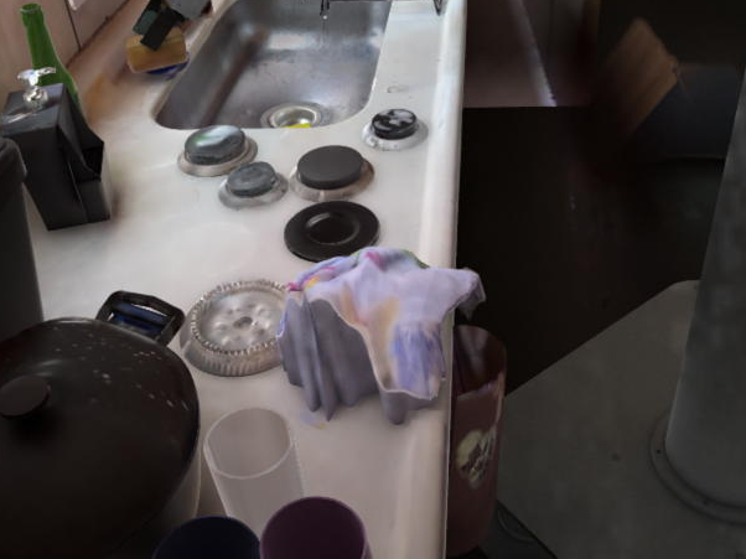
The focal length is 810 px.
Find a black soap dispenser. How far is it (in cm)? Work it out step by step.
Position in the image: (66, 198)
Edge pixels: (23, 90), (95, 223)
Size in pixels = sqrt((95 - 23)^2 + (223 - 90)^2) = 151 px
Real size ≈ 18.1 cm
Distance from the camera = focal length * real size / size in pixels = 810 * 18.1 / 151 = 97.1 cm
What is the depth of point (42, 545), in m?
0.513
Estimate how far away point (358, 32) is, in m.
1.642
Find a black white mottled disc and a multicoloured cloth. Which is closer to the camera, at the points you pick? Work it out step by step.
Black white mottled disc: at (402, 129), depth ≈ 105.9 cm
Multicoloured cloth: at (398, 352), depth ≈ 68.6 cm
Comparison: 68.6 < 105.9
Closer: multicoloured cloth
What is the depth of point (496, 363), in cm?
78.5
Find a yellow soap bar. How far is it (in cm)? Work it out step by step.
Position in the image: (162, 58)
Edge pixels: (126, 57), (185, 43)
Size in pixels = sqrt((185 - 126)^2 + (57 - 43)^2) = 61 px
Real size ≈ 9.6 cm
Distance from the camera = focal length * real size / size in pixels = 810 * 9.6 / 61 = 127.5 cm
